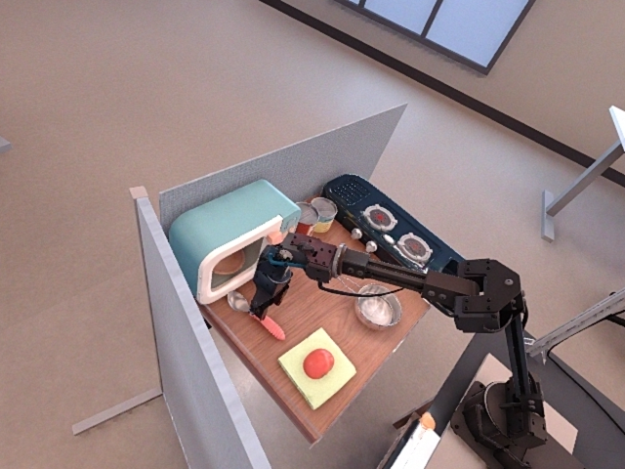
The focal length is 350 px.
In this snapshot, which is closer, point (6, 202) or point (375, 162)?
point (375, 162)

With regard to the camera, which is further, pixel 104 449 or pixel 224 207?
pixel 104 449

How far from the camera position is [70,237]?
4.775ft

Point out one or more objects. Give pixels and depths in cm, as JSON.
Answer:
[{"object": "yellow-green cloth", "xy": [331, 380], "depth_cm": 61.7}, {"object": "tomato", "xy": [315, 361], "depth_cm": 60.6}, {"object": "spoon", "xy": [238, 303], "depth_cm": 67.1}]

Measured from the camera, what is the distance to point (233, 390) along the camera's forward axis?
0.385 meters

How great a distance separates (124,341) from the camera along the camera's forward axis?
4.108 ft

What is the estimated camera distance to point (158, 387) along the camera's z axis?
1170mm

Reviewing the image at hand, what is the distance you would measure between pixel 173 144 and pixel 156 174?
278 mm

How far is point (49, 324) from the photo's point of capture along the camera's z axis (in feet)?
4.001

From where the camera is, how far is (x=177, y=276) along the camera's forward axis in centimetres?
45.5

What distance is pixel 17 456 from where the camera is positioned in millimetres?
979

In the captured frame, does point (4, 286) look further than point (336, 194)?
Yes

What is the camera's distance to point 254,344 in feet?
2.061

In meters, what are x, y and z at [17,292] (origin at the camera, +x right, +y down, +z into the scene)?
(-1.052, 0.207, 1.259)

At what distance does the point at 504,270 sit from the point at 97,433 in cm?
121.5

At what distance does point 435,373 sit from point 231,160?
152.7 centimetres

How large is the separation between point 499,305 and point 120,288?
1.371m

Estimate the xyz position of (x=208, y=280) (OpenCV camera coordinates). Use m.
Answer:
(-0.173, 0.077, 0.587)
